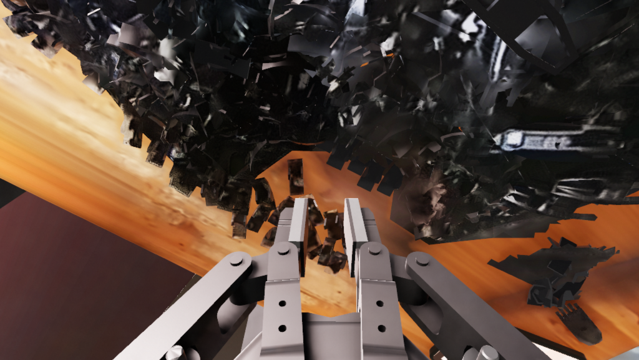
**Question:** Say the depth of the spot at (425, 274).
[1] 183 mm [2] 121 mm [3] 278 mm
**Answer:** 2

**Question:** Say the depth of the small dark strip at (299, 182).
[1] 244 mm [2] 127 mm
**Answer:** 1

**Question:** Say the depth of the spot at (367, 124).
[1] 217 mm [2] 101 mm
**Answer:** 1

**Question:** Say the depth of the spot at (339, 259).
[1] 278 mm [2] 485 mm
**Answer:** 1

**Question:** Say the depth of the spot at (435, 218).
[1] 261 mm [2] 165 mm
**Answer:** 1

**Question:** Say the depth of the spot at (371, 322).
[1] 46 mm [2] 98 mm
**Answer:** 2

